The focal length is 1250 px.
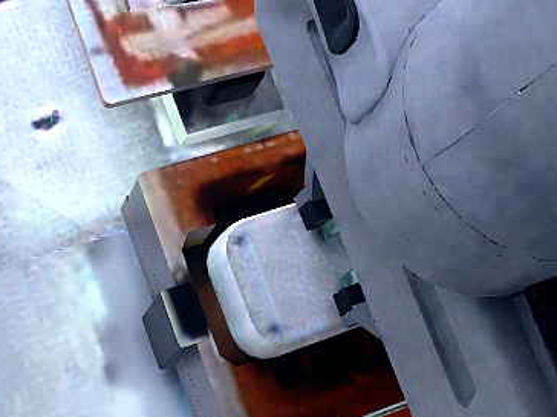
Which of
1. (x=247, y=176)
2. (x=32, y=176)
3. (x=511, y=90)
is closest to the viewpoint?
(x=511, y=90)

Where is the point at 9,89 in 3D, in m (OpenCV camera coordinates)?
(-0.129, -0.057, 0.599)

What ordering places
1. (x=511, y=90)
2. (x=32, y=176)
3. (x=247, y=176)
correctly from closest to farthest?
(x=511, y=90) → (x=247, y=176) → (x=32, y=176)

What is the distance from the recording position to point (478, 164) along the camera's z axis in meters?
0.33

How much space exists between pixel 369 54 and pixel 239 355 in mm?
221

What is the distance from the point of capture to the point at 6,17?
61.0 cm

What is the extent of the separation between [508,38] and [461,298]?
0.406 ft

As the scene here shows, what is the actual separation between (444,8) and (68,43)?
0.31 m

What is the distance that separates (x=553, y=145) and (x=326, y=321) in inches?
8.80

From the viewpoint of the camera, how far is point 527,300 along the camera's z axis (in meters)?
0.39

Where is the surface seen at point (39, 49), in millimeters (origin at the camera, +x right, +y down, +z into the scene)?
(-117, -78, 609)

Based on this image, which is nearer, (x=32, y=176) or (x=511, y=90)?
(x=511, y=90)

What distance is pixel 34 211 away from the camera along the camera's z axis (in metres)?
0.58

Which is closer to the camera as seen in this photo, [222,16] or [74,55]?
[222,16]

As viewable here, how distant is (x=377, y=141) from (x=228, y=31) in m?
0.22

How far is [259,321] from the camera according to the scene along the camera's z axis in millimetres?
495

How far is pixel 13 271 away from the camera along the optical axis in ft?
1.84

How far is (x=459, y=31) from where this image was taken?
32.7 centimetres

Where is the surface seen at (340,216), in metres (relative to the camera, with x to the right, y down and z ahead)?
(0.023, 0.003, 0.455)

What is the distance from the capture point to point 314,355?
562mm

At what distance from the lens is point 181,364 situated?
552 millimetres

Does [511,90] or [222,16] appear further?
[222,16]
